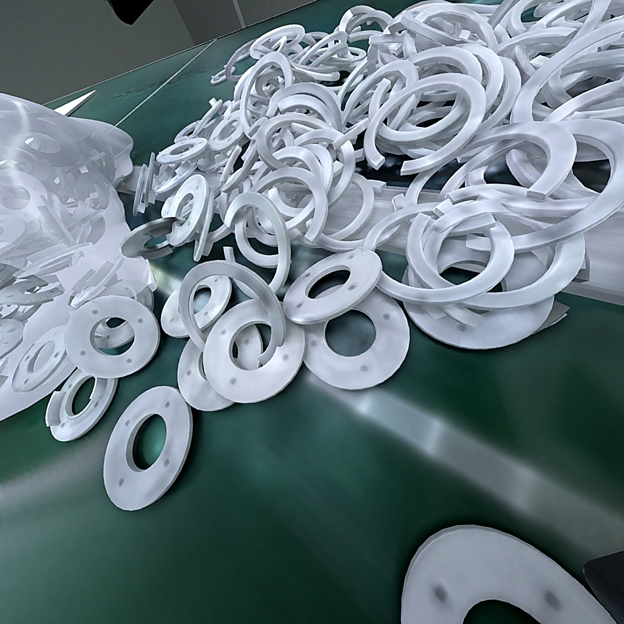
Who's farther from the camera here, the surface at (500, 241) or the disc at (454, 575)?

surface at (500, 241)

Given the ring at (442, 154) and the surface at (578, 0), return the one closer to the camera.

ring at (442, 154)

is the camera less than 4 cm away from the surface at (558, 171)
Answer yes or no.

no

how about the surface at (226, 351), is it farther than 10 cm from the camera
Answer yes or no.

no

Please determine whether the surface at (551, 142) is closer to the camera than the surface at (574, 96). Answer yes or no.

yes

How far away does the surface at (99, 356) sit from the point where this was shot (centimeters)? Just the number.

10.5

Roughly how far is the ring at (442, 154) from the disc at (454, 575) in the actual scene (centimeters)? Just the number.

14.2

